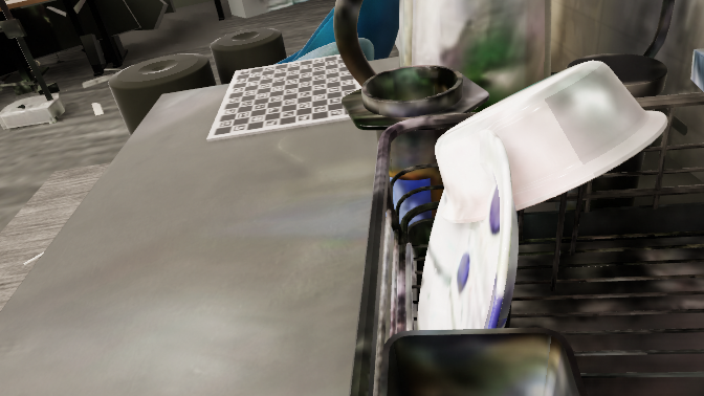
Q: the camera and the spot at <622, 154> less than 10 inches apart? (Y/N)
A: Y
Q: Please tell me the depth of the white bowl at <551, 127> as seen from the camera. Use inches.
A: 8.6
Q: i need the depth for the spot at <381, 147>
Use inches.
A: 11.9
